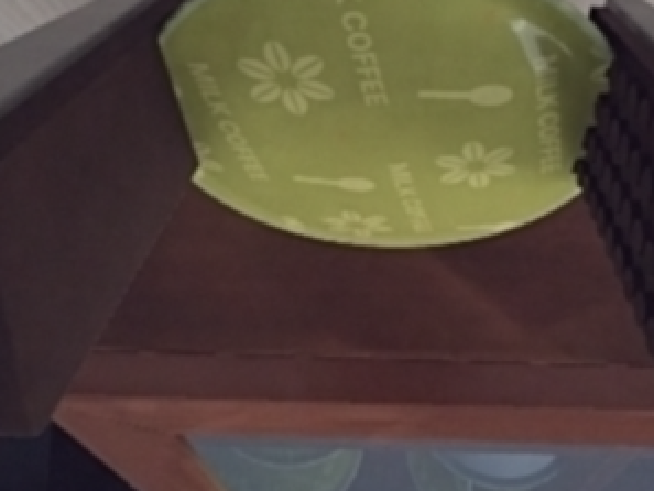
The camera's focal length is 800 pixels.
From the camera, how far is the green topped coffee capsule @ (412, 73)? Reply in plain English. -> I'd say 79 millimeters.
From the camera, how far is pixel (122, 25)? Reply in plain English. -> I'd say 79 millimeters.
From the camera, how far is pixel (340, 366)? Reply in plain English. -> I'd say 151 millimeters.
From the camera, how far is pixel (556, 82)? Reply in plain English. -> I'd say 79 millimeters.
